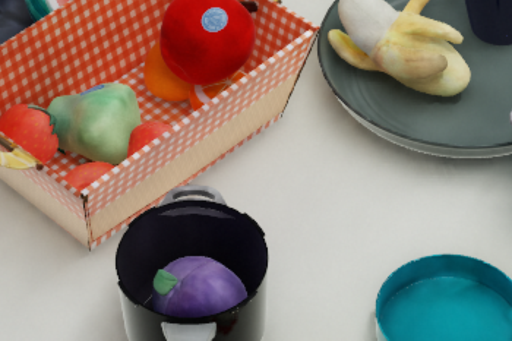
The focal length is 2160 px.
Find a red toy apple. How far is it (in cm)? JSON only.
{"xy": [187, 41], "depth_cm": 177.3}
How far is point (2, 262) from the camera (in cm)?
172.9
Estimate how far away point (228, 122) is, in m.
1.765
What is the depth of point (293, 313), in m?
1.674
